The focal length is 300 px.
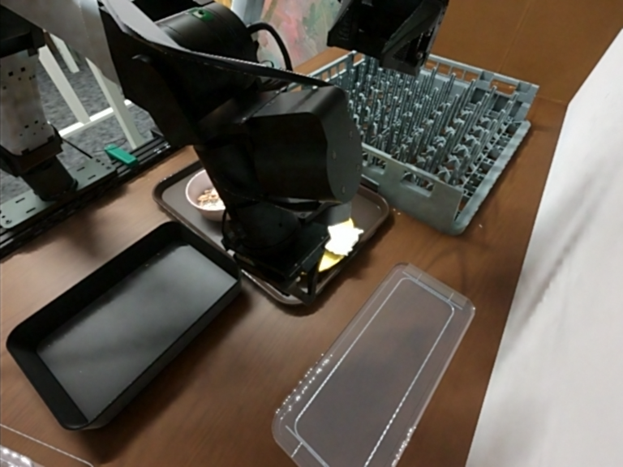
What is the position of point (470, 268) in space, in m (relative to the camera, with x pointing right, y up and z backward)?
(0.274, -0.061, -0.522)

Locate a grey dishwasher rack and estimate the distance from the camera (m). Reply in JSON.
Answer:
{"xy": [498, 105], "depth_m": 0.817}

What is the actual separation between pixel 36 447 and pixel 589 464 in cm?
53.6

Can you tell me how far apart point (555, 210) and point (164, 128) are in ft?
1.983

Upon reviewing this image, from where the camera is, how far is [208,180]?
605 millimetres

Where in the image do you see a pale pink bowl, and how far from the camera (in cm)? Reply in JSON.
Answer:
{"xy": [201, 180], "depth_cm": 59.4}

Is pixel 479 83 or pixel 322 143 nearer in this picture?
pixel 322 143

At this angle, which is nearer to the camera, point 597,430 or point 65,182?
point 597,430

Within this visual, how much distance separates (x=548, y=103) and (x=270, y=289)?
98.8 centimetres

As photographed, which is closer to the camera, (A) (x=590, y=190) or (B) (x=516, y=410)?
(B) (x=516, y=410)

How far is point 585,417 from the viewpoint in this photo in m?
0.219

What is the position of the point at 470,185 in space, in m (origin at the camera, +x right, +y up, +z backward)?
(0.330, 0.100, -0.629)

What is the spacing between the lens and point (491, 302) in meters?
0.482

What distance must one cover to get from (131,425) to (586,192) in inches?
26.78

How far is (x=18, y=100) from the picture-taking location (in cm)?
36.0

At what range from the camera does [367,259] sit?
531mm

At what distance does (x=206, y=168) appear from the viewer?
0.234m

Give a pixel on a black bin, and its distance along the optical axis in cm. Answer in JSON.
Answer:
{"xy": [128, 330], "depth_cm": 44.0}

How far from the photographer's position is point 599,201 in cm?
37.6

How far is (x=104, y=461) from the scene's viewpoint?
34.7 cm

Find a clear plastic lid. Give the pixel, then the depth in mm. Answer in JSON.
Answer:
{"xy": [357, 426], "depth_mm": 371}
